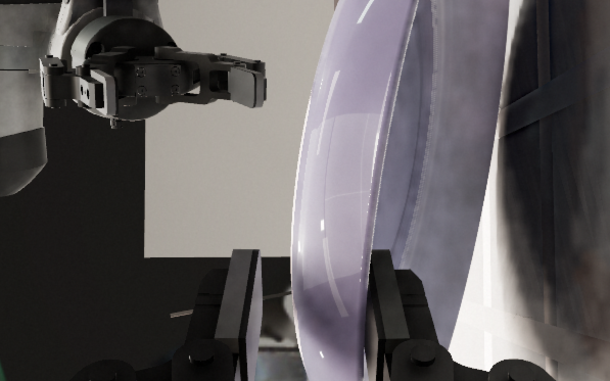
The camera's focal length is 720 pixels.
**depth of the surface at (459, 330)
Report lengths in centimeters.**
40.7

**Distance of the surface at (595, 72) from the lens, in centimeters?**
23.0

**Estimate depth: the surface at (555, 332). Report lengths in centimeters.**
26.4

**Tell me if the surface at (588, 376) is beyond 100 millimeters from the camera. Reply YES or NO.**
YES

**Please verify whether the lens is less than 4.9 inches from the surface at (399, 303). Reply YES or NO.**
NO

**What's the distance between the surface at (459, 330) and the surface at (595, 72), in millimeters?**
212

